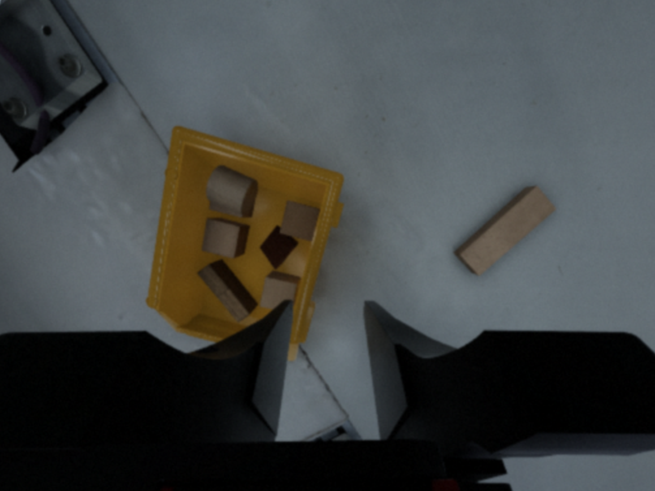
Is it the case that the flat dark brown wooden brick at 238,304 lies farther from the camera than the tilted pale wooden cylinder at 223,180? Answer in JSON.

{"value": true}

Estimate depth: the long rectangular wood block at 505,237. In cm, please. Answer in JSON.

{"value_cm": 24.6}

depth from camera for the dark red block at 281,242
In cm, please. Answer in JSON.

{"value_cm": 24.9}

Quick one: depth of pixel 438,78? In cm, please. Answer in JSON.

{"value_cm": 24.9}

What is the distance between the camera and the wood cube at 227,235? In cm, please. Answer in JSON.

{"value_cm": 23.6}

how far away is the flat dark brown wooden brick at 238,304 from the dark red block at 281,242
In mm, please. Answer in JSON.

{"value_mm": 70}

